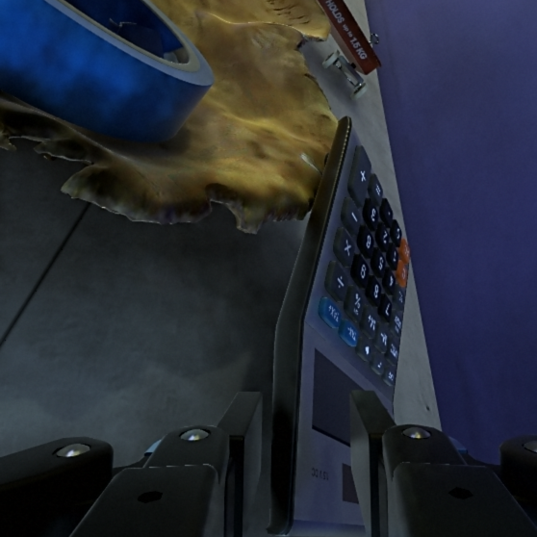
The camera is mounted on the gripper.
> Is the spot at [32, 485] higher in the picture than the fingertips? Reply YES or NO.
NO
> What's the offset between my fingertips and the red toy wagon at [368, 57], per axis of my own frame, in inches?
right 2.3 inches, up 10.3 inches and forward 9.3 inches
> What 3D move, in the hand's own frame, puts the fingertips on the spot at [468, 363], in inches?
right 4.5 inches, down 0.5 inches and forward 6.8 inches
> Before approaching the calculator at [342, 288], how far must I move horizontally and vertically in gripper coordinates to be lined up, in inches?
right 0.5 inches and up 1.5 inches
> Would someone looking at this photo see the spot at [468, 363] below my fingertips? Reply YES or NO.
NO
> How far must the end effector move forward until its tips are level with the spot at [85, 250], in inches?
0.4 inches
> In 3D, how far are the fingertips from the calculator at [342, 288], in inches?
1.8 inches
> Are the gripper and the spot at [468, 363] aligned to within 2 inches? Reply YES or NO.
NO
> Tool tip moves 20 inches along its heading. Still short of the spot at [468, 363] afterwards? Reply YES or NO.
NO
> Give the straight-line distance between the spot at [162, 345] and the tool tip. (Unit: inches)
2.2 inches
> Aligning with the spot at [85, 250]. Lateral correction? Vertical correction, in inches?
left 2.9 inches and up 2.0 inches
